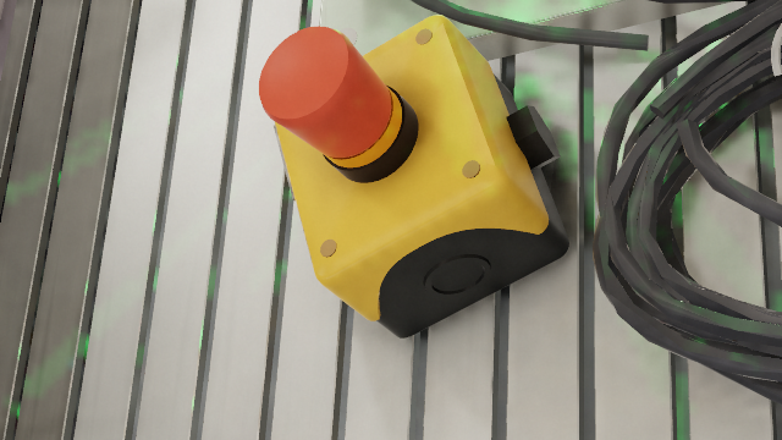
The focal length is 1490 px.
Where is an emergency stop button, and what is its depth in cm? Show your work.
Position in the image: (386, 224)
Endpoints: (383, 42), (466, 307)
Size in pixels = sqrt((466 - 383)^2 + (307 - 42)^2) = 278 px
True size: about 9.1 cm
Depth = focal length * true size / size in pixels = 1490 * 9.1 / 278 = 48.8 cm
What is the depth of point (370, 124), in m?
0.445
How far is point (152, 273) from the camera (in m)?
0.580
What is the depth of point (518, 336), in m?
0.483
